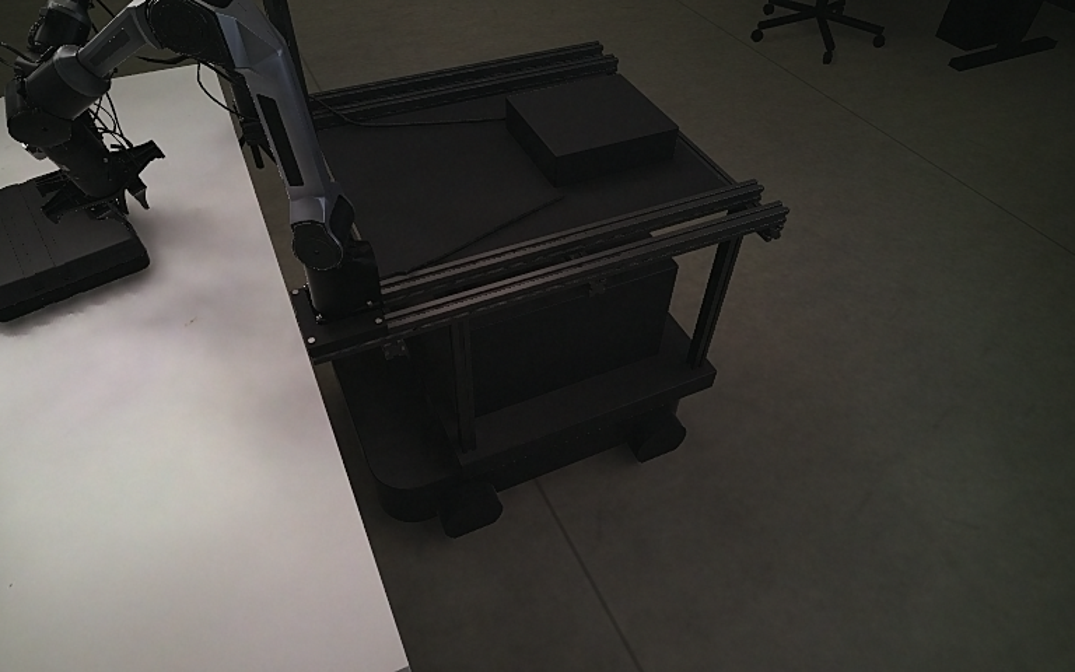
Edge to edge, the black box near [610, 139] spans 0.3 m.
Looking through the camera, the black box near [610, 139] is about 1.3 m away.
